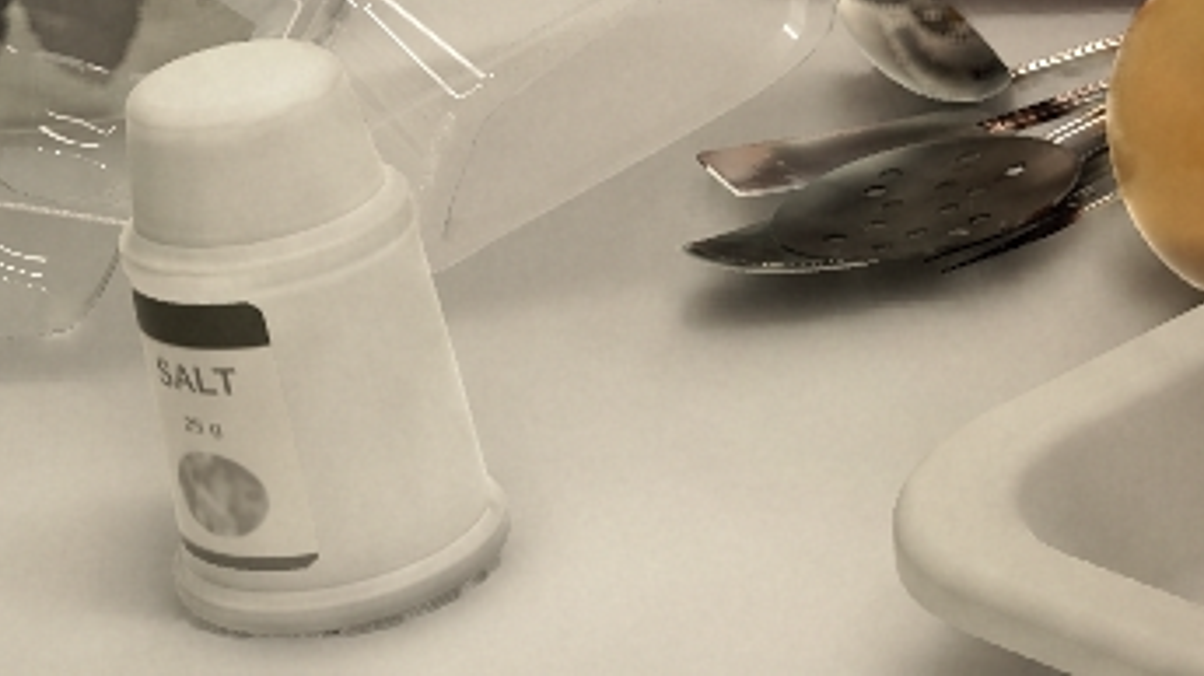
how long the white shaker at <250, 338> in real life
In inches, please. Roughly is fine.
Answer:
3
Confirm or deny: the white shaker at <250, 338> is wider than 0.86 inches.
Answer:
yes
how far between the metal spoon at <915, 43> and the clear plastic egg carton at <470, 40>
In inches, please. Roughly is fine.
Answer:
3
